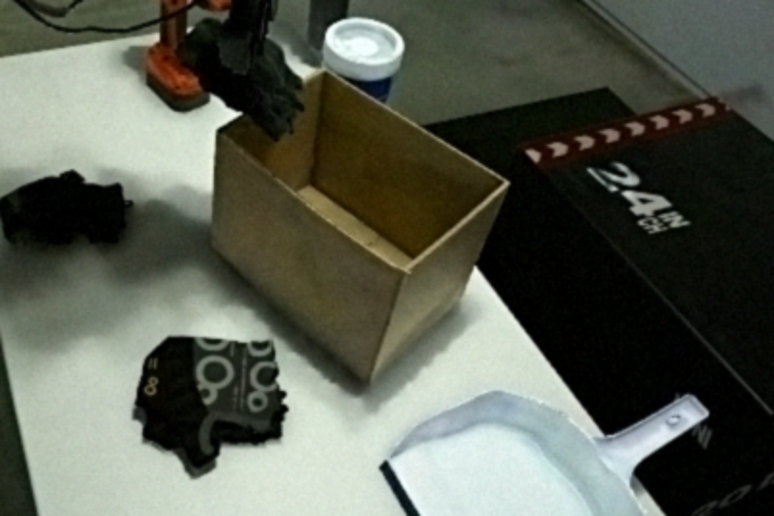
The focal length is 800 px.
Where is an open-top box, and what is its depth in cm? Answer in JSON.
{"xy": [409, 289], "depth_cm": 83.0}
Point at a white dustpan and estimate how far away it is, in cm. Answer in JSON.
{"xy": [488, 463], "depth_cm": 87.8}
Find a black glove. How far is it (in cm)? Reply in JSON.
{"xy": [201, 58], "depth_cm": 85.8}
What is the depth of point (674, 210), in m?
1.749
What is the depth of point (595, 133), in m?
1.931
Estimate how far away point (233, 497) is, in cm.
82.9
